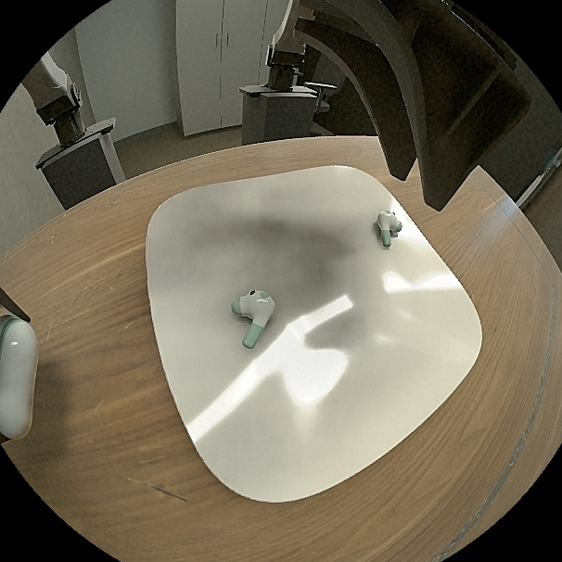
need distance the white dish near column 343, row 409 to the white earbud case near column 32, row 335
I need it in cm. Roughly 16.0 cm
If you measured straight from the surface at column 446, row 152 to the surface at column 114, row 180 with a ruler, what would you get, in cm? Roughly 53.3 cm
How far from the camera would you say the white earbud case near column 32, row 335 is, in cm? Roughly 5.5 cm
